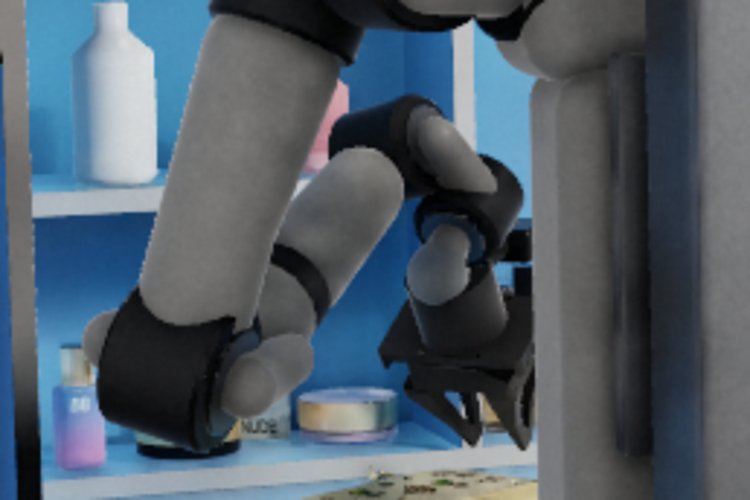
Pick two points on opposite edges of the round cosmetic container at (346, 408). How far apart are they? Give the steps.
Real size ~ 7.1 cm
Opposite edges: (300, 408), (398, 408)
Size in the image = 398 - 300 = 98 px
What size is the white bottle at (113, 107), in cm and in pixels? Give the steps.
Real size ~ 12.7 cm
Opposite edges: (109, 3), (116, 185)
Size in the image = sqrt((116 - 109)**2 + (185 - 3)**2) = 182 px
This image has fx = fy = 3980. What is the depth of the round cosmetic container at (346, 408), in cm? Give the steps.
Depth = focal length * real size / size in the image = 3980 * 7.1 / 98 = 288.3 cm
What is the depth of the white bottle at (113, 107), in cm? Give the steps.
Depth = focal length * real size / size in the image = 3980 * 12.7 / 182 = 277.7 cm
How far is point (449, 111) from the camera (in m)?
2.839
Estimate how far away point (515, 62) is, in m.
2.215
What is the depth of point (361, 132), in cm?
246.4
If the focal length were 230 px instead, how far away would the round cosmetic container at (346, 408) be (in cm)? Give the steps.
Depth = focal length * real size / size in the image = 230 * 7.1 / 98 = 16.7 cm
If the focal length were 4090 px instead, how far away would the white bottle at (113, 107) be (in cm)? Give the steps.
Depth = focal length * real size / size in the image = 4090 * 12.7 / 182 = 285.4 cm
